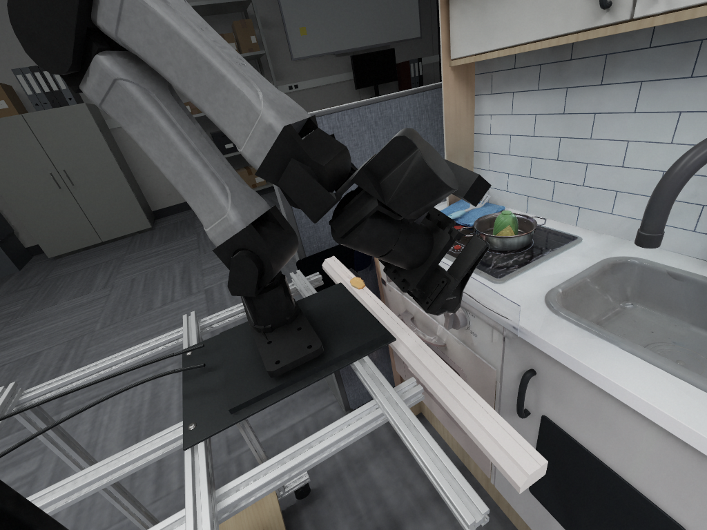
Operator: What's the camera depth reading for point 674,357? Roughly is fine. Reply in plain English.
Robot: 38 cm.
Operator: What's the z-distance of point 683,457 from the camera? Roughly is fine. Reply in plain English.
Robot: Close to 28 cm.
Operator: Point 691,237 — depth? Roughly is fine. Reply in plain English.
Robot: Estimated at 43 cm.
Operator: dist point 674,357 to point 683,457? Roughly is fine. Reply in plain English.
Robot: It comes to 15 cm.
